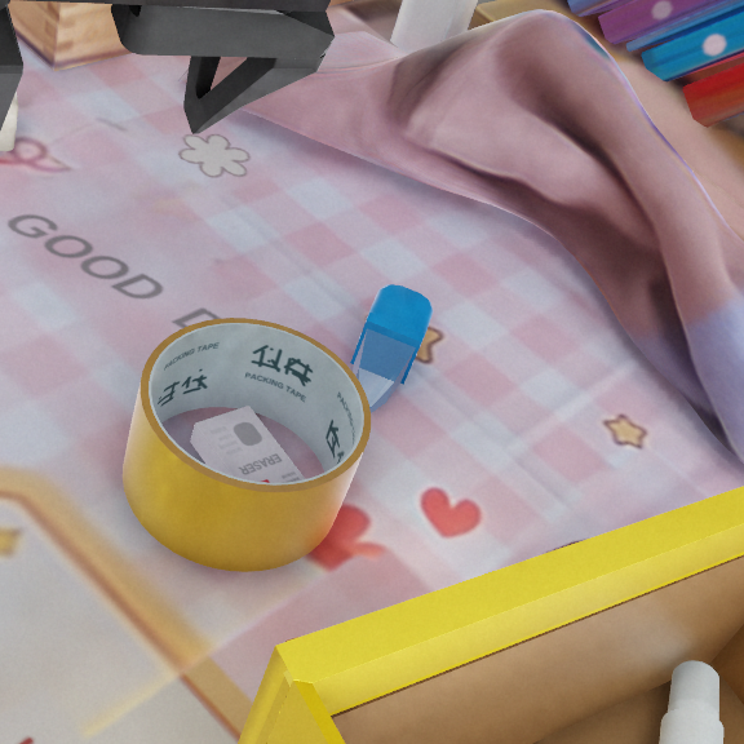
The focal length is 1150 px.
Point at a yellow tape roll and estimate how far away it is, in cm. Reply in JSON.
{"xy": [175, 491], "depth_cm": 38.6}
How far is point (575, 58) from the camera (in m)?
0.587
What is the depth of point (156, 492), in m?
0.393
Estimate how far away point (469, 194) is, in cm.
60.1
